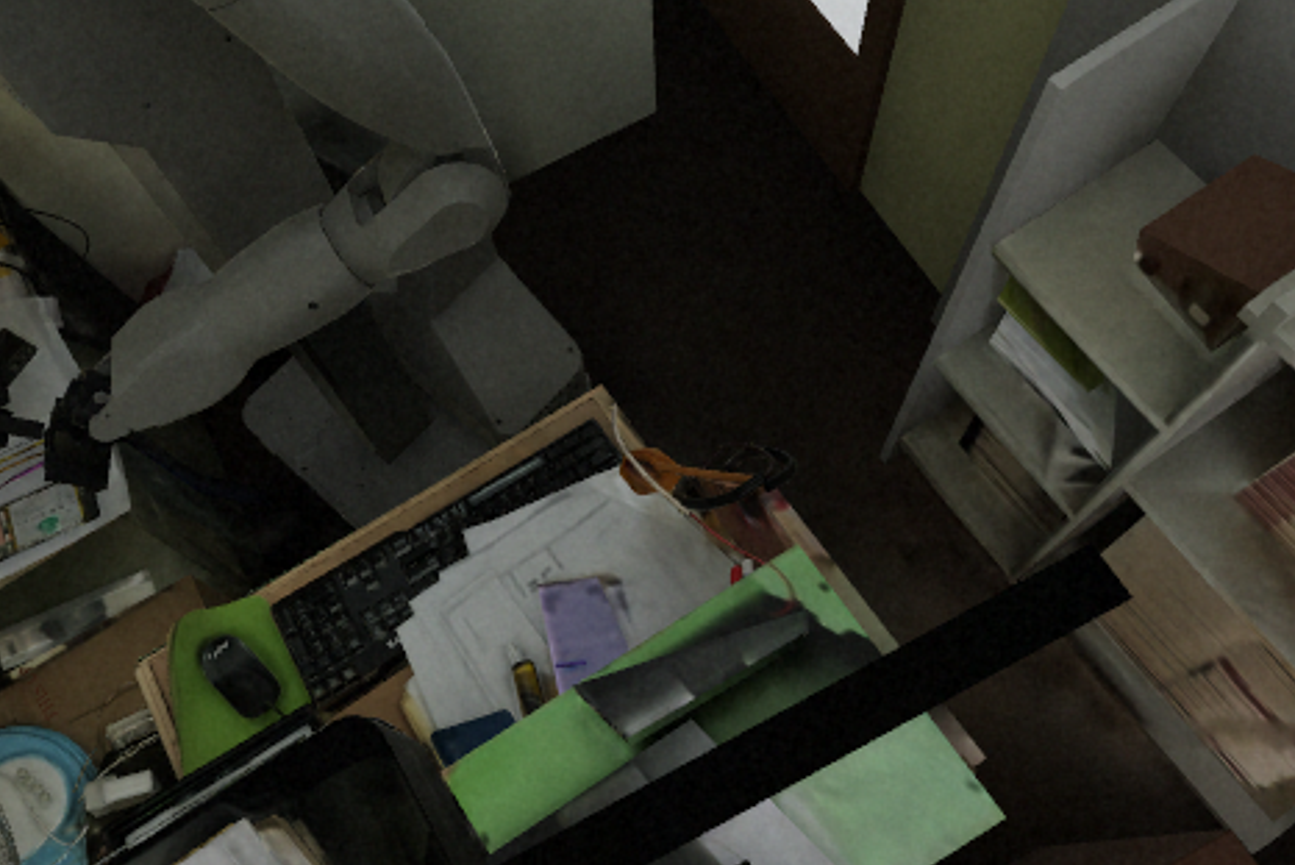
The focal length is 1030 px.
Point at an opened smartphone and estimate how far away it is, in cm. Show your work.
Pixel: (56, 510)
Opposite edges: (11, 528), (80, 498)
Size in pixels = sqrt((80 - 11)^2 + (528 - 498)^2) = 75 px
Physical size ≈ 9.6 cm
Distance = focal length * physical size / size in pixels = 1030 * 9.6 / 75 = 131.8 cm
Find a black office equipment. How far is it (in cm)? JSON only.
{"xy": [376, 816], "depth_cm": 90.0}
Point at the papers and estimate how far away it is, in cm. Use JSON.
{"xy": [573, 543], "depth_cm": 115.7}
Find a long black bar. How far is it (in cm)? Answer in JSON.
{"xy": [665, 841], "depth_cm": 45.1}
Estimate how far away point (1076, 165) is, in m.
1.299
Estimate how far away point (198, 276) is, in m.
1.944
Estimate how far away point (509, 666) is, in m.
1.108
